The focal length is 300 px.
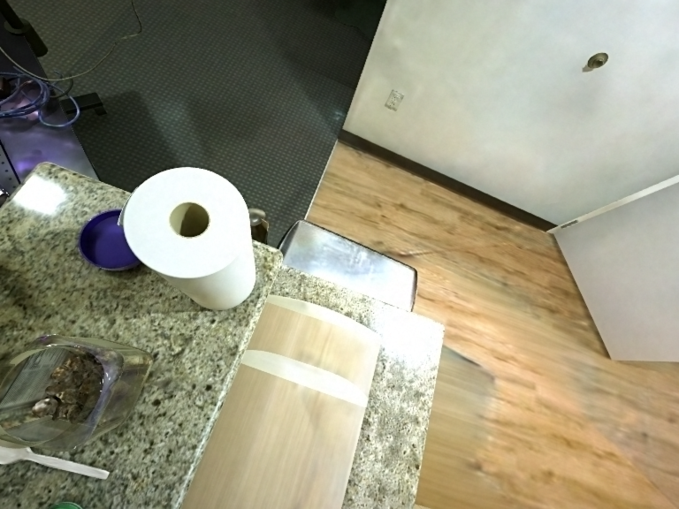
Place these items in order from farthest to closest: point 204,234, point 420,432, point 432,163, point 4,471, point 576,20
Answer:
1. point 432,163
2. point 576,20
3. point 420,432
4. point 4,471
5. point 204,234

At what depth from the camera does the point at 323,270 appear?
97.8cm

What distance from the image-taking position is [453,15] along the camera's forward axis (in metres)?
1.159

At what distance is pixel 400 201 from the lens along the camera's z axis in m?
1.921

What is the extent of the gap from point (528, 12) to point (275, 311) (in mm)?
1362

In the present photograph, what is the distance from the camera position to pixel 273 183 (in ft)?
5.746

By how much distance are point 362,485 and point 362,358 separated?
10.20 inches

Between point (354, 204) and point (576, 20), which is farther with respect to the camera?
point (354, 204)

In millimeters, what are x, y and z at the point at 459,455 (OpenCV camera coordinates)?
(615, 1032, 1534)

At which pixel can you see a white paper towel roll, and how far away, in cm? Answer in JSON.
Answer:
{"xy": [199, 208], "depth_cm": 35.2}

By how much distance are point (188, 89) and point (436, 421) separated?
235.8 centimetres

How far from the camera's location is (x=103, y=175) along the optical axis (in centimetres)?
154.1

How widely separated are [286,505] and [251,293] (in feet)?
1.356

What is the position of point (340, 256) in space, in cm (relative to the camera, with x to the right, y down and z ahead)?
(0.4, 0.7, 100.8)

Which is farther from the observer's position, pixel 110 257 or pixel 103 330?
pixel 110 257

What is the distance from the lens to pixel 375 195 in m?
1.890

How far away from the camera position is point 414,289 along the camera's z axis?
1.036 m

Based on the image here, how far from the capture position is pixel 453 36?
1222mm
